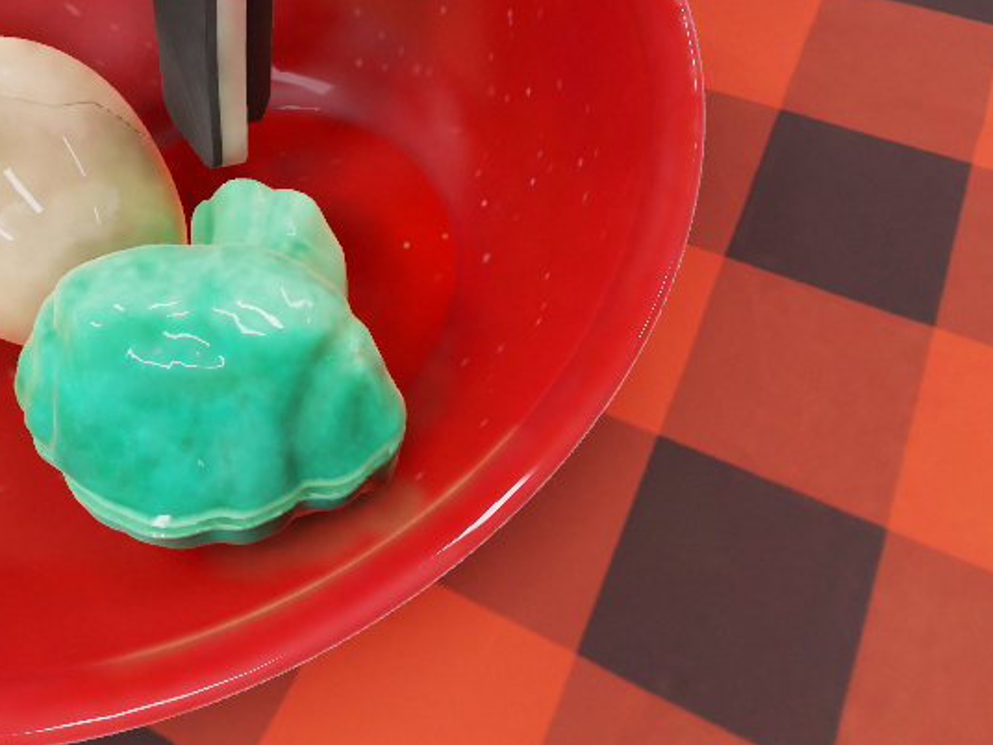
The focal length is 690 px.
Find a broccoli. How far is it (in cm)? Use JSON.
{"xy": [173, 408], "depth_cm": 8.9}
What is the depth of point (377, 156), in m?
0.15
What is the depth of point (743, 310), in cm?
13.6
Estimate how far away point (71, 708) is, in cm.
6.4
